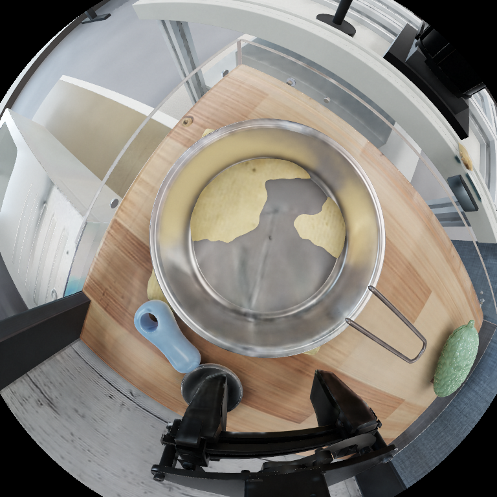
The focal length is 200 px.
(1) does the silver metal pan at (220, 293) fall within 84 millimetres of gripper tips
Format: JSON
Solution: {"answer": true}
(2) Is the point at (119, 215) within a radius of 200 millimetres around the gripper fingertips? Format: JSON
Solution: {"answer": true}
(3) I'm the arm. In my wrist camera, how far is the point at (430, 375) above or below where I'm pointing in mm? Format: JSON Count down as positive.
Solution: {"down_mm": 51}
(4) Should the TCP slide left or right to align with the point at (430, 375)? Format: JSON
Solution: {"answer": "right"}
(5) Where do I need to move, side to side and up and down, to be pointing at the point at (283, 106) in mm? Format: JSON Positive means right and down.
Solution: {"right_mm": 8, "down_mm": -170}
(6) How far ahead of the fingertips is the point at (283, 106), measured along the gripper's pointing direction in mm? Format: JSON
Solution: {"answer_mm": 11}
